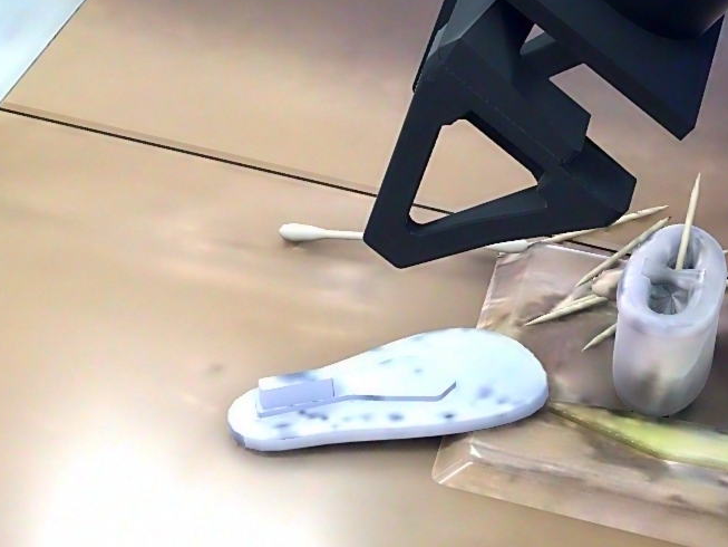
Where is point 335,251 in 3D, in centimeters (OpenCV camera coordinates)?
(-0.9, -0.7, 108.9)

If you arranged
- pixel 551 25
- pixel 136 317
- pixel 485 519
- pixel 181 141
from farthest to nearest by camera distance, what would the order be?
pixel 181 141 > pixel 136 317 > pixel 485 519 > pixel 551 25

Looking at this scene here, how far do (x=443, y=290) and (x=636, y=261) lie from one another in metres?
0.08

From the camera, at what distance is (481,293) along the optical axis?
1.07m

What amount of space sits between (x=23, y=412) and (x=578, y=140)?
222mm

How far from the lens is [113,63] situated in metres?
1.18

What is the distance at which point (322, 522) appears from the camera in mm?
978

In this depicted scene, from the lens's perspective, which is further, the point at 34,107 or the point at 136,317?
the point at 34,107

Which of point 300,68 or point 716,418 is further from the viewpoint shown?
point 300,68

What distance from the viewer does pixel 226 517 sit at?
97.8 cm

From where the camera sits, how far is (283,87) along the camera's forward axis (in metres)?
1.17

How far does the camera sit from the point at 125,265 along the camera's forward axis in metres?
1.08

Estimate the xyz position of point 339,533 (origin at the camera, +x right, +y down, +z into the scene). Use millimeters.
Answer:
(-7, 76, 975)

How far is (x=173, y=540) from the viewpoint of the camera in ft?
3.18

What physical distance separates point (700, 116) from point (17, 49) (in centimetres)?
24.2

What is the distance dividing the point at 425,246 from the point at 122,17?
30.5 centimetres

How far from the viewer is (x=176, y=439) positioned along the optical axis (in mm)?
1007
